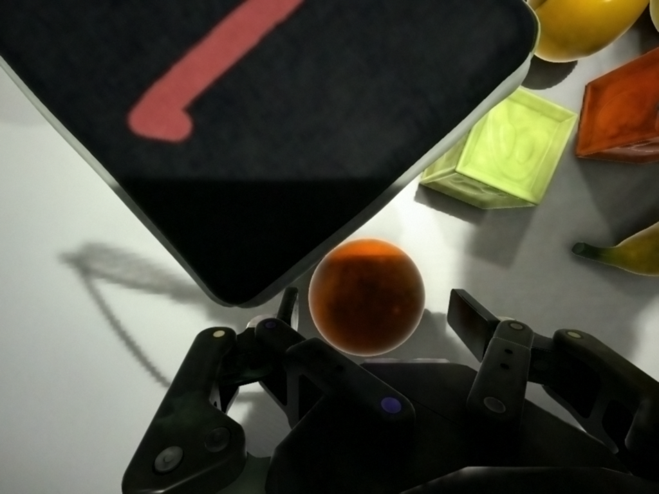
Estimate the real-world distance between the yellow banana seen at (643,252) and the orange fruit seen at (382,307).
Options: 4.6 cm | 9.5 cm | 19.6 cm
19.6 cm
Verify: the yellow banana seen at (643,252) has smaller depth from the camera than the orange fruit seen at (382,307).
Options: No | Yes
No
Camera-to-point at (653,290) range?
Options: 15.6 cm | 22.4 cm
22.4 cm
Is the point at (448,201) more distant from the camera than 10 cm?
Options: Yes | No
Yes
Estimate the camera's range to the point at (553,12).
Options: 9.1 cm | 5.1 cm | 16.2 cm | 2.9 cm
16.2 cm
So how far is the point at (497,182) from the point at (385,211)?
Options: 1.1 cm | 2.1 cm | 7.4 cm | 4.0 cm
7.4 cm
Which one is more in the foreground, the point at (69,309) or the point at (497,182)?
Options: the point at (69,309) | the point at (497,182)
the point at (497,182)
How far is the point at (102,446) from me, looking through this camera?
Options: 38.1 cm | 67.0 cm | 21.7 cm | 117.8 cm
21.7 cm
